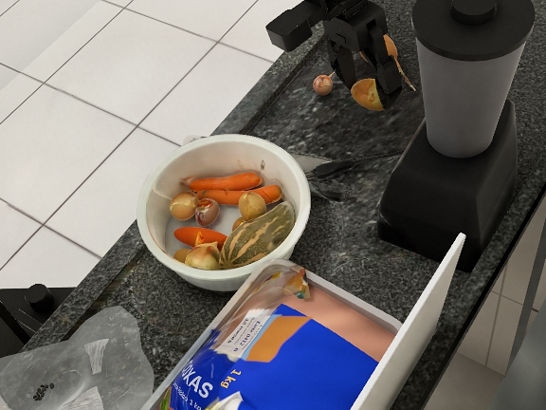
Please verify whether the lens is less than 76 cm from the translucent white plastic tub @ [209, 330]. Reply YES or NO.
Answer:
NO.
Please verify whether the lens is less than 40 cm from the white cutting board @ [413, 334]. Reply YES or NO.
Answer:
NO.
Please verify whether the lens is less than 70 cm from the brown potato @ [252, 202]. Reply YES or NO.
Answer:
NO.
